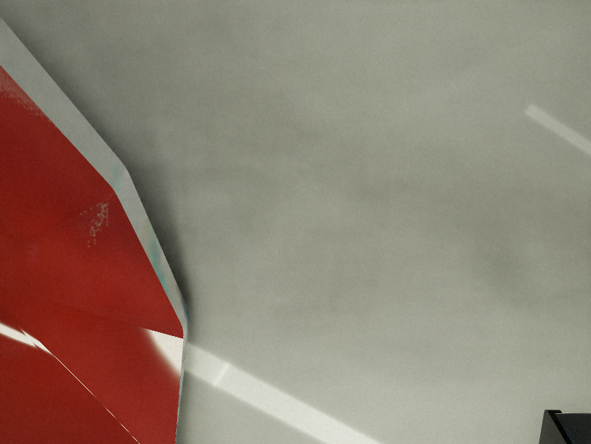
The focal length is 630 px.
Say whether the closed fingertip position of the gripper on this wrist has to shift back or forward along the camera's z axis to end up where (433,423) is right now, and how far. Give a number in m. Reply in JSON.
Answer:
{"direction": "forward", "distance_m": 0.021}

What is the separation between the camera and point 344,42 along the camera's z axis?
0.098 m

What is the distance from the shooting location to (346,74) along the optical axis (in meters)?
0.100

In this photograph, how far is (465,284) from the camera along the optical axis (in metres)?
0.111

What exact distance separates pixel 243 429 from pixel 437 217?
0.054 meters

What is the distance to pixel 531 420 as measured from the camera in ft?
0.391

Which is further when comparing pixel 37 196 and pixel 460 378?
pixel 460 378

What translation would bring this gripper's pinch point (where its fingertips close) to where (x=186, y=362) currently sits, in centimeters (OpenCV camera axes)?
(-1.3, -0.4, 1.8)

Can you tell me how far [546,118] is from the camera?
101 millimetres

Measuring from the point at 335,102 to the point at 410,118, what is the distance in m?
0.012

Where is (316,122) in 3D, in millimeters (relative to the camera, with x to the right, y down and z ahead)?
(3, -16, 102)

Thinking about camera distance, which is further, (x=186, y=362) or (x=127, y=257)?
(x=186, y=362)

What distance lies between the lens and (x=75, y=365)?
4.39 inches

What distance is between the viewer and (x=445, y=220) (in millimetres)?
107

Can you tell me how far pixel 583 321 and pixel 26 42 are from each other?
0.104m

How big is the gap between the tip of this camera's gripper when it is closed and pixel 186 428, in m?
0.028

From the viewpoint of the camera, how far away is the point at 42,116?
0.240ft

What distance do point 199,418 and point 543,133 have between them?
0.261 ft

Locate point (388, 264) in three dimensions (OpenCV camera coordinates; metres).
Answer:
(0.016, 0.007, 0.110)

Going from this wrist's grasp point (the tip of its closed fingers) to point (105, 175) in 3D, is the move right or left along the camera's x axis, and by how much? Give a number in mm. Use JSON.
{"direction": "left", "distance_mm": 17}

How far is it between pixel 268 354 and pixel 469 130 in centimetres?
5.3

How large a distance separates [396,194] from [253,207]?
2.4 cm

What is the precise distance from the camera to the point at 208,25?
9.8 cm

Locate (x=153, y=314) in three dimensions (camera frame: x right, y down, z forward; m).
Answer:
(-0.024, 0.015, 0.106)
